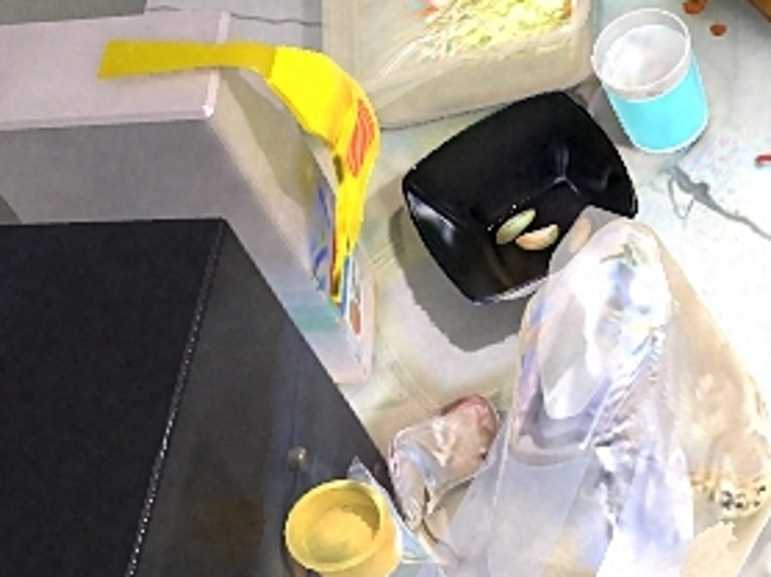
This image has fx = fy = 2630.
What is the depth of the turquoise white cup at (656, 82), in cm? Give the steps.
Real size ≈ 10.0 cm
Endpoints: (624, 16), (687, 143)
Apparent size = √((687 − 624)² + (143 − 16)²) = 142 px
Distance = focal length × real size / apparent size = 2630 × 10.0 / 142 = 185.2 cm
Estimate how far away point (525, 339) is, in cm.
164.9
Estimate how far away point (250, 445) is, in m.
1.59
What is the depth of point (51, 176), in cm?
169.1
